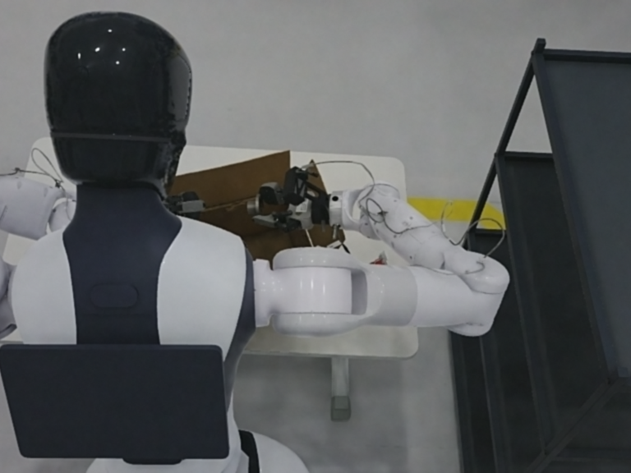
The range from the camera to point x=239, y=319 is 0.97 m.
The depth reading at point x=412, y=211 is 1.33 m.
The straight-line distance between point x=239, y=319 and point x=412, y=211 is 0.48 m.
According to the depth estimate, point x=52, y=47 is 0.83 m from the camera.
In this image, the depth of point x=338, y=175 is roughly 2.01 m.
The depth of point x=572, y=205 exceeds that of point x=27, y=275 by 0.43 m.
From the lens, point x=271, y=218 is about 1.47 m away.
